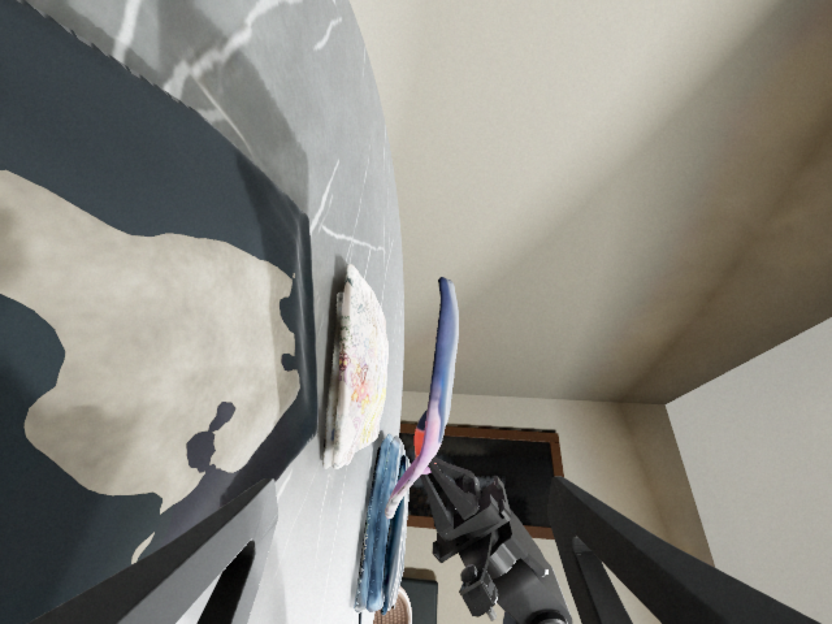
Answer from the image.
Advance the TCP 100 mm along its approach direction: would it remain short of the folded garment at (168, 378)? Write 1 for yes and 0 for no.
0

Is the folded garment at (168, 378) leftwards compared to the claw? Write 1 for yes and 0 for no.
1

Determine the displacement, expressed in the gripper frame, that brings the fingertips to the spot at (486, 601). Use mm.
Right 68 mm, down 258 mm and forward 139 mm

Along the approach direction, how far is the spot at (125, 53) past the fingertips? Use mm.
Around 123 mm

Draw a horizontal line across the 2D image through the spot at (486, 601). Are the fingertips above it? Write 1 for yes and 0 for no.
1

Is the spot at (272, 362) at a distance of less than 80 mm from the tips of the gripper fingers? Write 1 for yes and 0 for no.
0

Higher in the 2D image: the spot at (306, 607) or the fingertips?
The fingertips

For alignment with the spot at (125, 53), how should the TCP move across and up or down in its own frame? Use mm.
Left 144 mm and up 157 mm

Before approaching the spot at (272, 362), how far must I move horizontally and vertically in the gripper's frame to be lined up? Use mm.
Left 95 mm and down 18 mm

